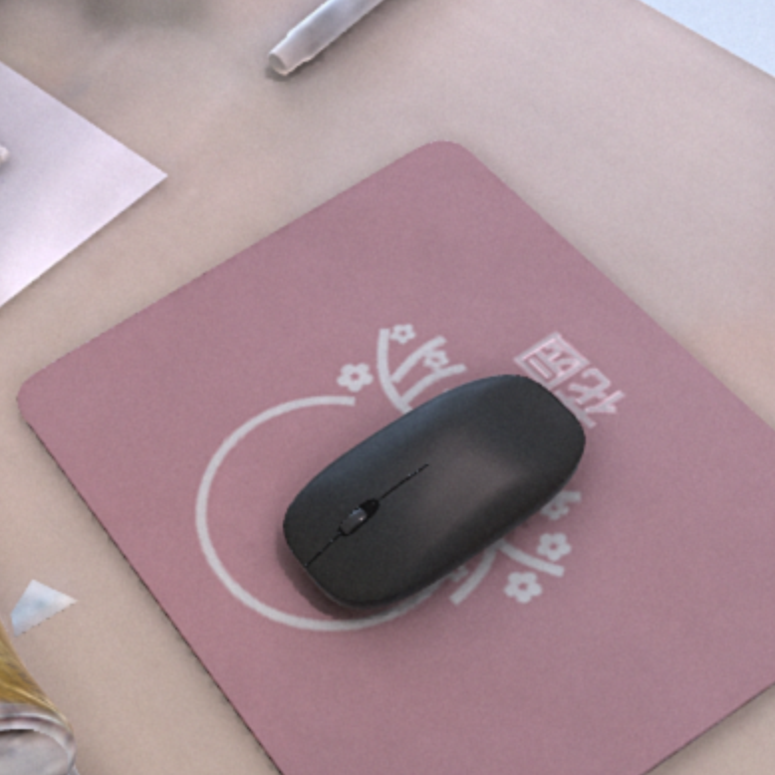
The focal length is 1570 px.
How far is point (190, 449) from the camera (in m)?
0.585
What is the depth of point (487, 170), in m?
0.632
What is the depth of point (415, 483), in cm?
53.0
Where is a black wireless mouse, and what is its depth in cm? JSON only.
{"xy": [463, 441], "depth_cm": 53.6}
